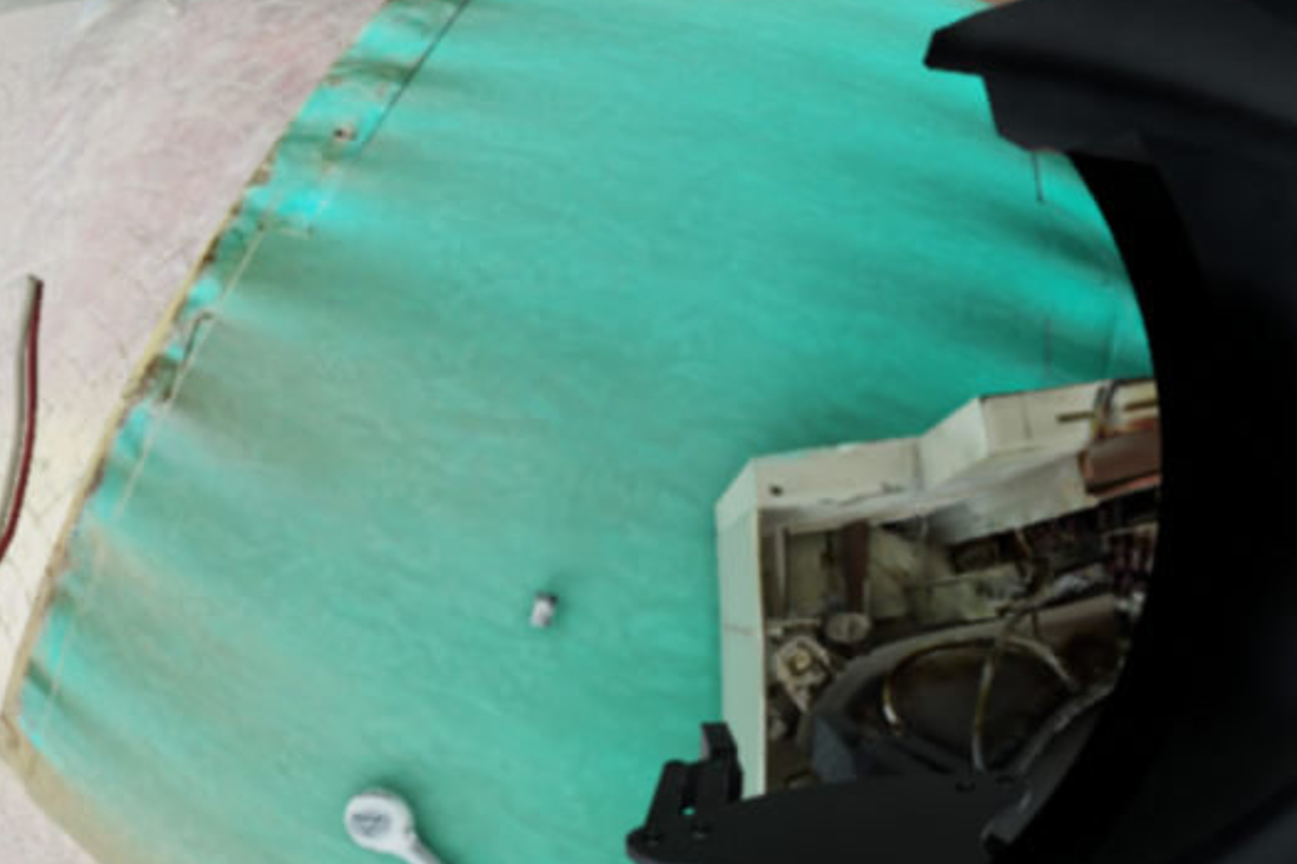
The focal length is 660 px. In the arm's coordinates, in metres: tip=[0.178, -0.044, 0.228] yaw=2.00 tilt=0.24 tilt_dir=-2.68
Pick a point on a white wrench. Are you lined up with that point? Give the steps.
White wrench: pixel (377, 825)
Where the gripper would land: (710, 697)
Error right in the picture ≈ -0.166 m
Error up in the picture ≈ -0.074 m
Picture right, in the arm's axes = (cos(yaw), sin(yaw)) = (cos(2.00), sin(2.00)) = (-0.416, 0.909)
Picture up, in the arm's axes = (-sin(yaw), cos(yaw)) = (-0.909, -0.416)
Move = error right × picture right + error up × picture up = -0.166 × (-0.416, 0.909) + (-0.074) × (-0.909, -0.416) = (0.136, -0.120) m
New position = tip + move = (0.178, -0.044) + (0.136, -0.120) = (0.314, -0.164) m
Length of the move = √(0.136² + (-0.120)²) = 0.181 m
Lined up (within 0.02 m)? 0.181 ≥ 0.02, so no
